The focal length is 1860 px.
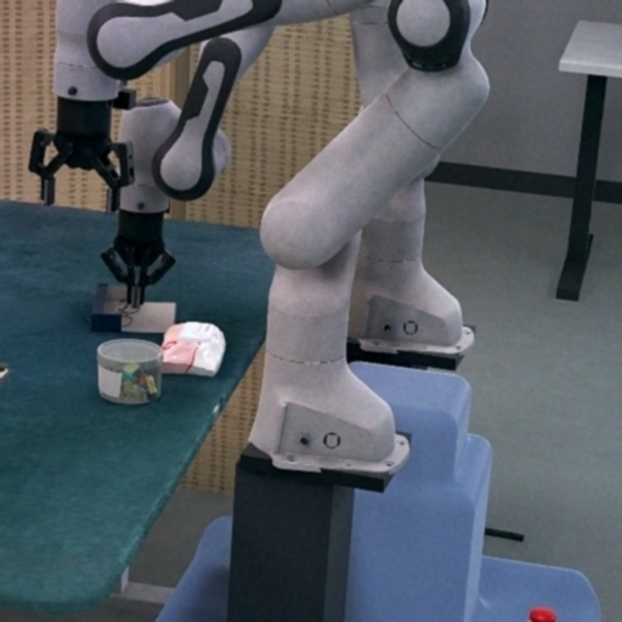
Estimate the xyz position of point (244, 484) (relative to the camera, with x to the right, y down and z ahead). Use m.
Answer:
(-0.091, 0.239, 2.565)

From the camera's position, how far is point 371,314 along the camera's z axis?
2.981m

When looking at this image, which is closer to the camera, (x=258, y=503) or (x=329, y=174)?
(x=329, y=174)

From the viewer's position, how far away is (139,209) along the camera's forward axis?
297.9 centimetres

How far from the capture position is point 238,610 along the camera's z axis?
2628 millimetres

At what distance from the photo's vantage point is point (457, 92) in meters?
2.349

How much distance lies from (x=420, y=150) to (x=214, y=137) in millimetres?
562

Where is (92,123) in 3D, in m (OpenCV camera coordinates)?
(-0.294, -0.253, 2.504)

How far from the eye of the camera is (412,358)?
9.736 ft

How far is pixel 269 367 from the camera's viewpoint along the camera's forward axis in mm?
2537

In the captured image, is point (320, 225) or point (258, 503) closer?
point (320, 225)

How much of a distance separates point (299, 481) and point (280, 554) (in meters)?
0.117

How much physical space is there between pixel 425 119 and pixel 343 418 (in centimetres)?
42.9

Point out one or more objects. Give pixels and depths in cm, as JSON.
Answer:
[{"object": "clear plastic tub", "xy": [131, 393], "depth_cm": 271.9}, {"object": "glasses case", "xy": [142, 322], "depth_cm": 306.1}]

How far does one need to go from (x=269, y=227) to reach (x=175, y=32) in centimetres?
27.5

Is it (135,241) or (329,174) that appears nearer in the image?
(329,174)

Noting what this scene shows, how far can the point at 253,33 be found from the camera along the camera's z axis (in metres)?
2.848

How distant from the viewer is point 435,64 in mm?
2319
